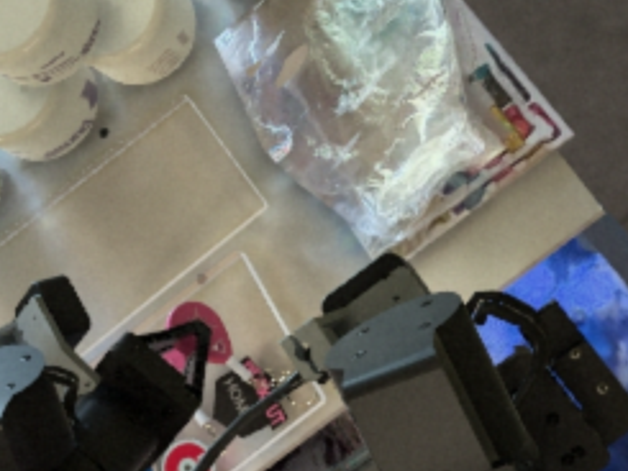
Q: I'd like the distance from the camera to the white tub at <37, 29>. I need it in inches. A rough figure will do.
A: 42 inches
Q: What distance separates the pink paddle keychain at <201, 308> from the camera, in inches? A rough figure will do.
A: 43 inches
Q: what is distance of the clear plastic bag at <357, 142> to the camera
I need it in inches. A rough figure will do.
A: 44 inches
